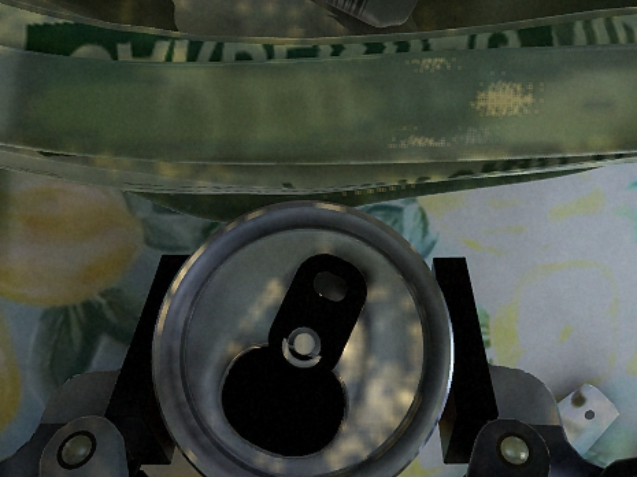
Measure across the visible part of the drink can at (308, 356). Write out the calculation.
True size ≈ 5.4 cm
Opposite edges: (152, 356), (453, 356)
Size in pixels = 453 - 152 = 301 px
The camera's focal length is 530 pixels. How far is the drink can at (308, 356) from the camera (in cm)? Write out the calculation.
Distance = focal length * true size / size in pixels = 530 * 5.4 / 301 = 9.5 cm
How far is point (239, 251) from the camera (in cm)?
10.4
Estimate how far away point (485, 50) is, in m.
0.050
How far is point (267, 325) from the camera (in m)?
0.099
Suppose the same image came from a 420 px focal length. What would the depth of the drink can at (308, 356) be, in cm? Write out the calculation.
Distance = focal length * true size / size in pixels = 420 * 5.4 / 301 = 7.5 cm
